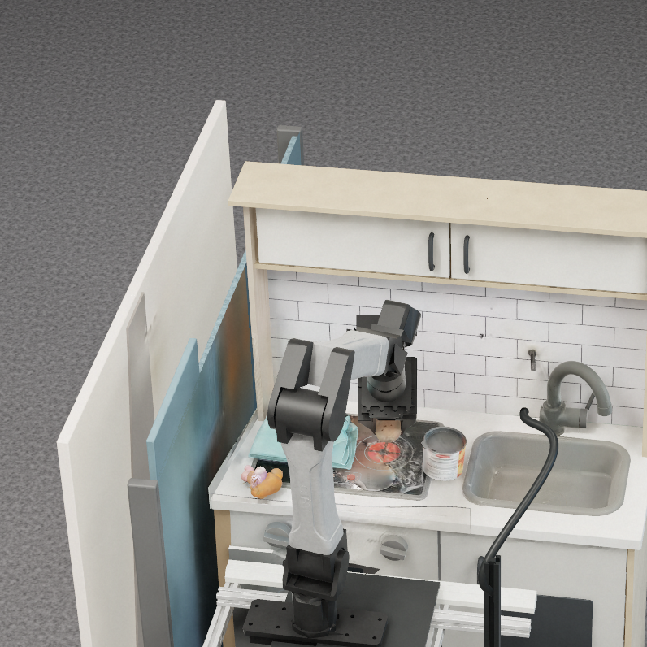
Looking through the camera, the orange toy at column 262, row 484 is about 4.0 m away.
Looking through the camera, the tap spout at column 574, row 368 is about 4.0 m away.
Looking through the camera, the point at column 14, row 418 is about 5.3 m away.
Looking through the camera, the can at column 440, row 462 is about 4.0 m away.
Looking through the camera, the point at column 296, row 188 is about 3.9 m away.
